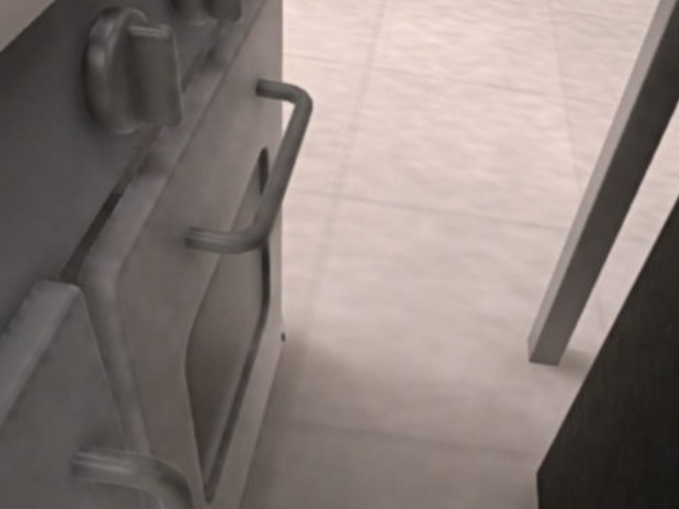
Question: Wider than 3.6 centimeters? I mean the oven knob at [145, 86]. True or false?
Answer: false

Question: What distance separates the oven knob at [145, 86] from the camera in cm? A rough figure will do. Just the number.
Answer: 20

